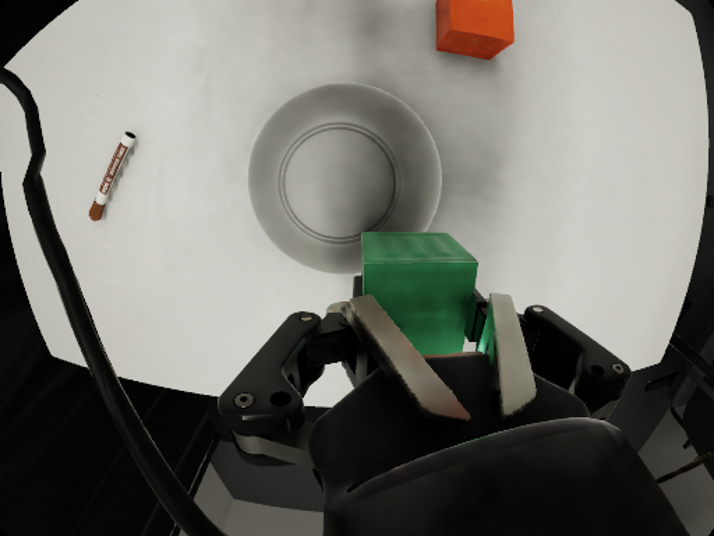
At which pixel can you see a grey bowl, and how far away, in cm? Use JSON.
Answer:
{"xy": [381, 180], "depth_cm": 20.3}

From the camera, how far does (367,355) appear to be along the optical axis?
0.100 m

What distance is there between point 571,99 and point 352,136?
9.49 inches

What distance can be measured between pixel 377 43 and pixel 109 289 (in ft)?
1.446

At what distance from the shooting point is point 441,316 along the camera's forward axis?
0.478ft

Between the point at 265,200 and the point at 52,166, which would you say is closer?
the point at 265,200

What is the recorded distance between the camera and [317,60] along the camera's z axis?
230 mm

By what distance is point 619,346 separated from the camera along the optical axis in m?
0.329

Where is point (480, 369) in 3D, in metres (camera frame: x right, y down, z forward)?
(0.040, 0.033, 0.090)

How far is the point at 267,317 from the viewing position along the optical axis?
0.324 meters

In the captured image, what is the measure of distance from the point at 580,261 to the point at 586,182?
9.2 cm

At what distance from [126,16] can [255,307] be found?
400 mm

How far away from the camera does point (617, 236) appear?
273mm

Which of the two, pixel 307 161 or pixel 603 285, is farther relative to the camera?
pixel 603 285

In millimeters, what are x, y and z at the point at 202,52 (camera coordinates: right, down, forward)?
(-154, -215, 224)

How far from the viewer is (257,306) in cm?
31.9

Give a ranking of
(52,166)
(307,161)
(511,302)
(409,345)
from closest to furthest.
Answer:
(409,345), (511,302), (307,161), (52,166)

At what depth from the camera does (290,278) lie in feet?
1.004
